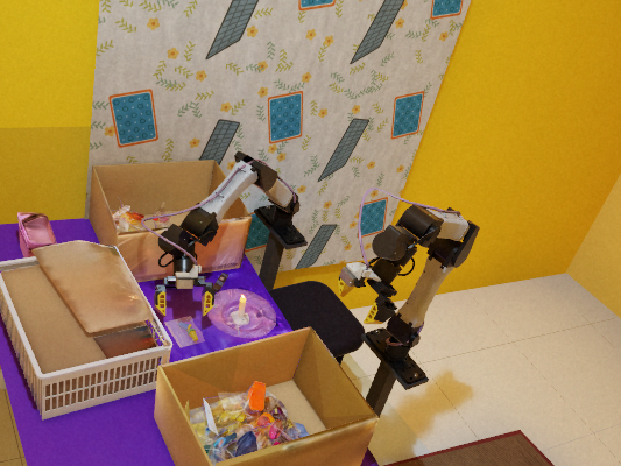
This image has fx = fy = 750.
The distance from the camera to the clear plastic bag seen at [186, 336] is 1.93m.
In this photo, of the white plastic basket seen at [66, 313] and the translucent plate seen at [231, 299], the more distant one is the translucent plate.
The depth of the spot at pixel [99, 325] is 1.72m.
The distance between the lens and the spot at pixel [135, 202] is 2.29m.
